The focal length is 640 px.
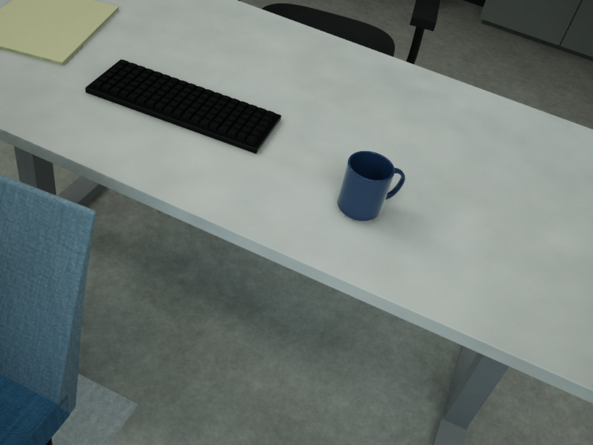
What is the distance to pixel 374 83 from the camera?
4.769 feet

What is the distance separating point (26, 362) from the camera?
1.031m

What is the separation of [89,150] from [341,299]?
3.323ft

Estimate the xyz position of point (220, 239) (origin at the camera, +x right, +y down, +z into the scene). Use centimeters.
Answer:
(-23.9, 5.2, 202.6)

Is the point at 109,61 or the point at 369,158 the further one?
the point at 109,61

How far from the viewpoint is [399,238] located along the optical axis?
1.091 m

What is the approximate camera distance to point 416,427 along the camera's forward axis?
5.430 ft

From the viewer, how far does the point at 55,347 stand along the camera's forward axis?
99.8cm

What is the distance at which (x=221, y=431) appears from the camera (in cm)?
155.8

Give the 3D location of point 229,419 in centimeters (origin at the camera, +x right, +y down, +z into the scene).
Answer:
(-16.7, 48.6, 158.5)

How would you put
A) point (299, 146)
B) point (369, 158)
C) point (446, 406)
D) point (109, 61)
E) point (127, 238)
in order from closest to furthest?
point (369, 158) < point (299, 146) < point (109, 61) < point (446, 406) < point (127, 238)

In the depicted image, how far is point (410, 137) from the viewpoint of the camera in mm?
1318

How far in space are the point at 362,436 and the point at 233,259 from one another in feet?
2.174

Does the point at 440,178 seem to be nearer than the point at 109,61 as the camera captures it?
Yes

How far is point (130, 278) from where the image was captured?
1852mm

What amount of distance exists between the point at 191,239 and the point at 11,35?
0.847 m

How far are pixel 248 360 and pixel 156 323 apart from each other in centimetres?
27.4
